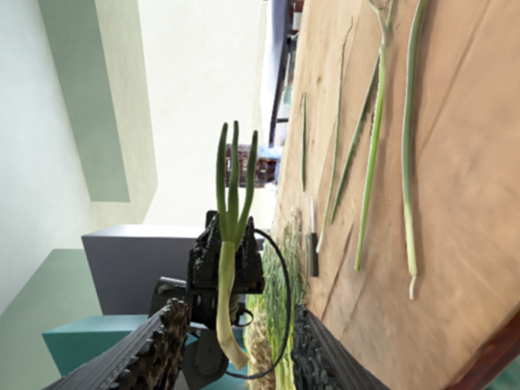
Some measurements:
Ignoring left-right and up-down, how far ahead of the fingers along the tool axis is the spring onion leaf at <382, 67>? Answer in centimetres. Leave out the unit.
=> 31.3
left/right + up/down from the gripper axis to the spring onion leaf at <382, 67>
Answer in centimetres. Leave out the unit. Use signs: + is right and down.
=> [15.1, -9.0]
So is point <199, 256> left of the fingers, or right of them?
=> left
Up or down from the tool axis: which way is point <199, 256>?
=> down
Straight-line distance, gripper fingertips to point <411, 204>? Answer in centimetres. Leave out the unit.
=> 26.8
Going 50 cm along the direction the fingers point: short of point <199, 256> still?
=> No
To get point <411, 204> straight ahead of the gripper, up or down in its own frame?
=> down
